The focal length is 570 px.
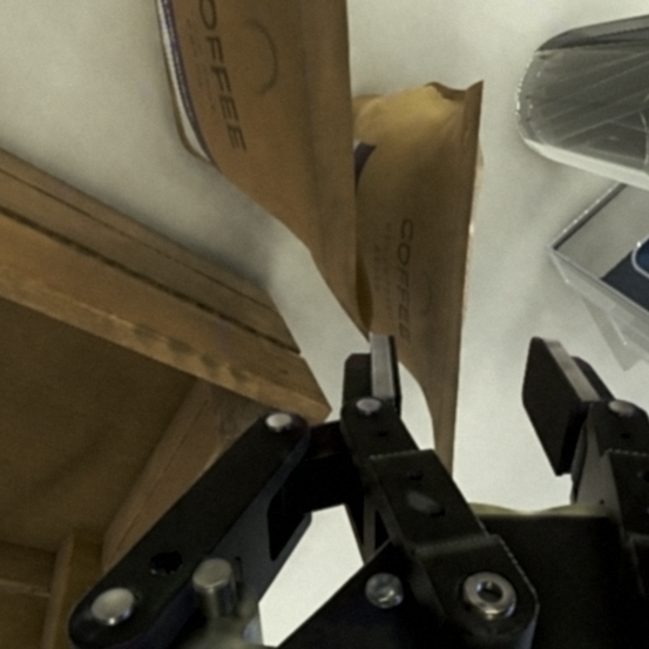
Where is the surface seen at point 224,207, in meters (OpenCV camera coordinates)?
(-0.050, -0.058, 0.318)

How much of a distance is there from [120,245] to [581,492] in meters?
0.205

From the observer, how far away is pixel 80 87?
285 millimetres

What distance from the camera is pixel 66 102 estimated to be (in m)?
0.286

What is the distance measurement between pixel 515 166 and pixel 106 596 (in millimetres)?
338

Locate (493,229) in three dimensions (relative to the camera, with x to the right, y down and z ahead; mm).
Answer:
(109, -56, 363)

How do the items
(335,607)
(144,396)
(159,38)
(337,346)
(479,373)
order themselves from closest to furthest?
(335,607) → (159,38) → (144,396) → (337,346) → (479,373)

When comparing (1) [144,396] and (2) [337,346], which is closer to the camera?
(1) [144,396]

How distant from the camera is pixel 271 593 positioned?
0.428 metres

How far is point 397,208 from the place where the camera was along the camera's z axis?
0.218 m

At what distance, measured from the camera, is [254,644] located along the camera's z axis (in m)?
0.076

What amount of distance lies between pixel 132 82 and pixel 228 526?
0.254 m

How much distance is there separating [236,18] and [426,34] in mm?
182

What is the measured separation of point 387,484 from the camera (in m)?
0.088

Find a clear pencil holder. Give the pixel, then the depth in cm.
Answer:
(574, 117), 28.0 cm

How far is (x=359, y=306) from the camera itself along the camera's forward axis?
0.150 m

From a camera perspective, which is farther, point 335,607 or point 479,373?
point 479,373

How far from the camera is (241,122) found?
0.584 feet
